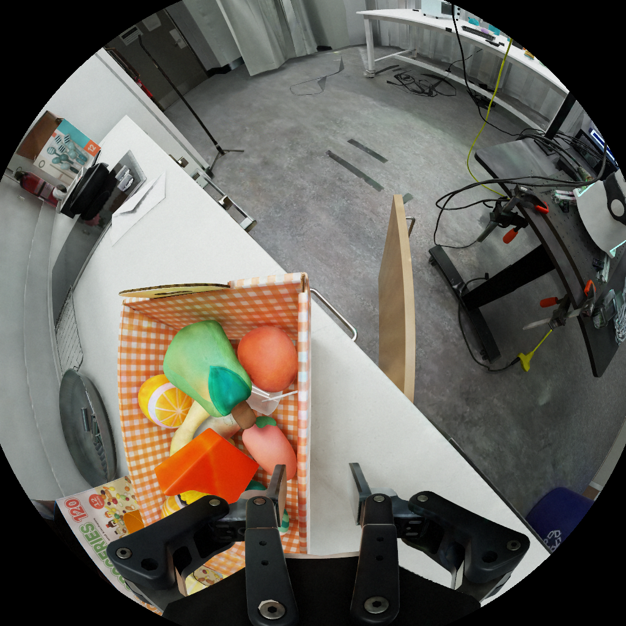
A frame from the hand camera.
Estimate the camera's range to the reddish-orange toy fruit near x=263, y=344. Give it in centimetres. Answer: I'd say 17.1 centimetres.
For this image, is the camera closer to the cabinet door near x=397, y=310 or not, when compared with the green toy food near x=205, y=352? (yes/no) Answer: no
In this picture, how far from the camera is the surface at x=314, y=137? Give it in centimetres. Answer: 135.5 centimetres from the camera.
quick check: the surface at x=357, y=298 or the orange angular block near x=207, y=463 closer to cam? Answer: Pretty sure it's the orange angular block near x=207, y=463.
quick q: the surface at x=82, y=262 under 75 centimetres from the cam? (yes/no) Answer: yes
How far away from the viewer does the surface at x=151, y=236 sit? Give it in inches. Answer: Looks like 12.0 inches.
